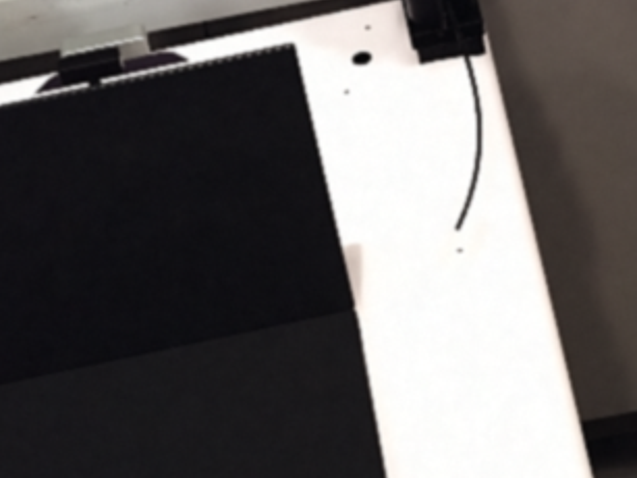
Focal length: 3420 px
Q1. From this vantage point, how far off is the surface at [303, 104] in meters? Tell me briefly.
A1. About 2.77 m from the camera.

Q2. For this image, determine the depth of the surface at [463, 352]. Report lengths in meters. Tell me briefly.
A2. I'd say 2.83 m.

Q3. How far is the surface at [61, 225] from where the picture was taken in meters? Tell me briefly.
A3. It's 2.81 m away.

Q4. Tell me how far it is between the surface at [61, 225] and the surface at [463, 352]. Report lengths in meters. Tell me briefly.
A4. 0.35 m or so.

Q5. Depth to the surface at [355, 156], please. Report lengths in meters. Tell me briefly.
A5. Somewhere near 3.03 m.

Q6. Tell me the distance from the viewpoint to the surface at [494, 406]. Report lengths in meters. Tell me briefly.
A6. 2.78 m from the camera.

Q7. What's the range from the camera to the surface at [490, 94] in meters? Tell me briefly.
A7. About 3.07 m.

